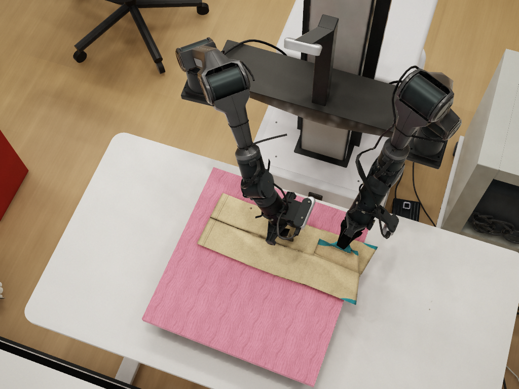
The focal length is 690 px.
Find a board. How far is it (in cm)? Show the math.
Pixel: (231, 287)
Edges: (177, 243), (341, 307)
Size in pixels = √((341 − 177)² + (307 − 243)²) = 176 px
Physical size ≈ 44.7 cm
Depth = focal length × physical size / size in pixels = 690 × 44.7 / 176 = 175.2 cm
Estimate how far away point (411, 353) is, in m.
1.70
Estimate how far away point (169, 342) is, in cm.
172.9
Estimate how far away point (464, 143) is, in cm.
265.7
